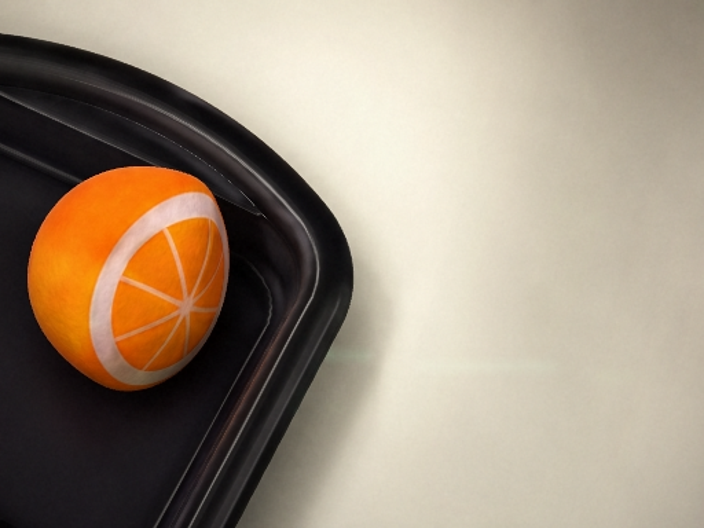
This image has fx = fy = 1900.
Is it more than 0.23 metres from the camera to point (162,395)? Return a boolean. True
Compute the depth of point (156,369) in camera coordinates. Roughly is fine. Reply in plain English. Close to 0.50 metres.
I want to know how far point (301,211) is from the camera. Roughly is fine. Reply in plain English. The depth is 0.51 metres.
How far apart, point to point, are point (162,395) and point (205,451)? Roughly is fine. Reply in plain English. Just about 0.02 metres.
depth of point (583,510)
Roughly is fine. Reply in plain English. I'd say 0.52 metres.
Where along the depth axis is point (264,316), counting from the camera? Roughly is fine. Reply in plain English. Point (264,316) sits about 0.53 metres away.
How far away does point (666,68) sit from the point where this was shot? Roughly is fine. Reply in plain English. Close to 0.59 metres.
